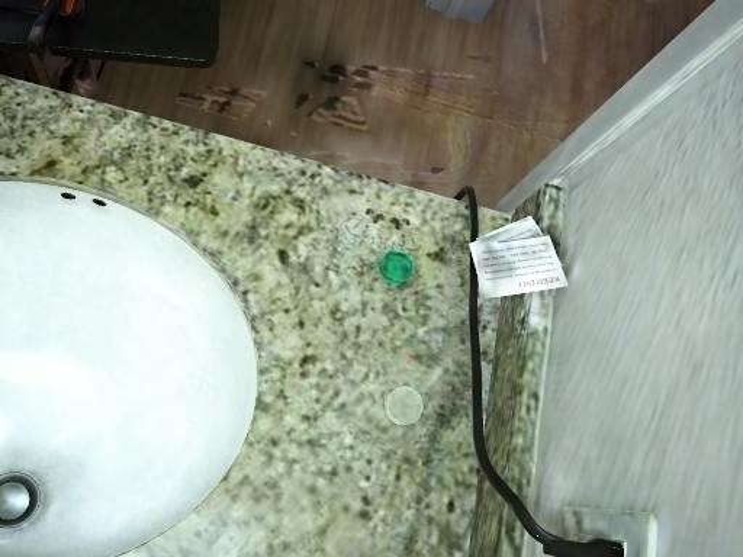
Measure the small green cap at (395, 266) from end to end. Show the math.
Physical size ≈ 3.4 cm
Edges: (388, 252), (403, 282)
Size in pixels = sqrt((403 - 388)^2 + (282 - 252)^2) = 34 px
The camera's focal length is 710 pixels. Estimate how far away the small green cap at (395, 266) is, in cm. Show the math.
Depth = focal length * physical size / size in pixels = 710 * 3.4 / 34 = 71.0 cm
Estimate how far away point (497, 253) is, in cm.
64.3
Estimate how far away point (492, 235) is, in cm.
65.4
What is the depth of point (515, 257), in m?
0.646
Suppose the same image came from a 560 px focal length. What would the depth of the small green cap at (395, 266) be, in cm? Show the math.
Depth = focal length * physical size / size in pixels = 560 * 3.4 / 34 = 56.0 cm
